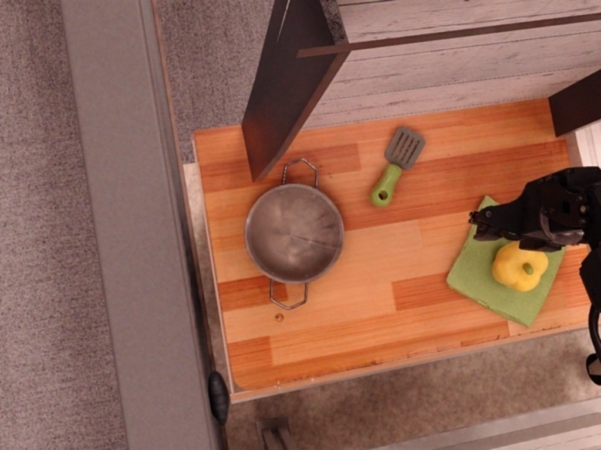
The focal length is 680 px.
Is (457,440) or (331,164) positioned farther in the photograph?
(457,440)

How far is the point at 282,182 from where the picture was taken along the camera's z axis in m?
0.67

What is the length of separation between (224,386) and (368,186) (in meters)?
0.26

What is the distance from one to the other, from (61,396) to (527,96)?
2.926 feet

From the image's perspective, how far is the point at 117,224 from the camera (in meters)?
0.47

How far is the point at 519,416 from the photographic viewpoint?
1.07 m

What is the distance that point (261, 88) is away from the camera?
0.53 metres

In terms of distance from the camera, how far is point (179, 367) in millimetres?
464

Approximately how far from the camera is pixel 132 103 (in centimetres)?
47.4

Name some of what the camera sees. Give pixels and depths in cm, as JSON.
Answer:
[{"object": "yellow pepper", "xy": [527, 264], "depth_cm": 65.8}, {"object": "wok", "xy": [299, 249], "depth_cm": 69.8}]

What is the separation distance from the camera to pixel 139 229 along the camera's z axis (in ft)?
1.54

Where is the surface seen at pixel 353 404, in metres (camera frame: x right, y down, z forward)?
(0.095, 0.324, 1.223)

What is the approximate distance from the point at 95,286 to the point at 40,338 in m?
0.13

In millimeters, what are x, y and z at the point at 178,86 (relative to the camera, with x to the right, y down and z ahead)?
(-221, -251, 1227)

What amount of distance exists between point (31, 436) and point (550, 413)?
854mm

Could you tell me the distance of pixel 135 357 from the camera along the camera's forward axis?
461 millimetres

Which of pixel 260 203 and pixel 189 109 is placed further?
pixel 189 109
